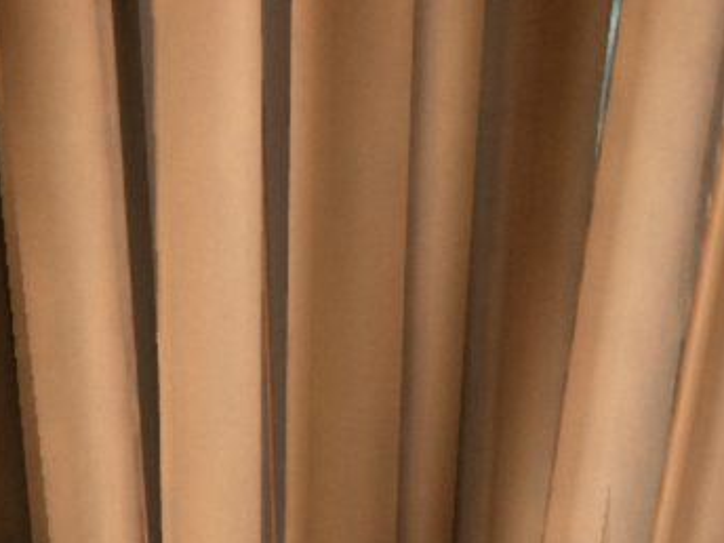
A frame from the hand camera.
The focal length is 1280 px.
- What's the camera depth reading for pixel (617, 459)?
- approximately 6.4 centimetres
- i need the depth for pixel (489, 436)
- approximately 6.6 centimetres
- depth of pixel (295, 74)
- approximately 5.8 centimetres
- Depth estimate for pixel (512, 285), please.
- approximately 6.4 centimetres
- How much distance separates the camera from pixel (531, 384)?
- approximately 6.5 centimetres
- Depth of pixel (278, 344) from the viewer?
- approximately 6.6 centimetres
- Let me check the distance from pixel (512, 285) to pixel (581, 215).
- approximately 0.5 centimetres
